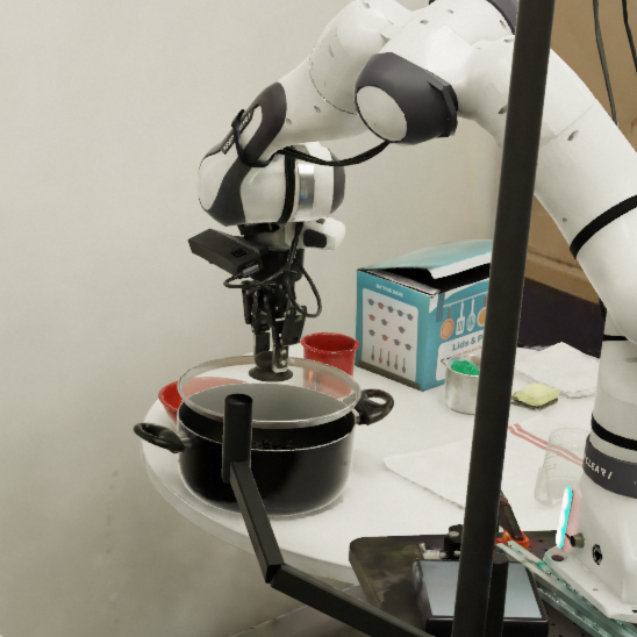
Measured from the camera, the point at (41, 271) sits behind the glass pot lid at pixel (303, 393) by 0.5 m.
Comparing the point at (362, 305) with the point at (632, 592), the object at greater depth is the point at (362, 305).
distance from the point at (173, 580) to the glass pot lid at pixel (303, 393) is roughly 1.0 m
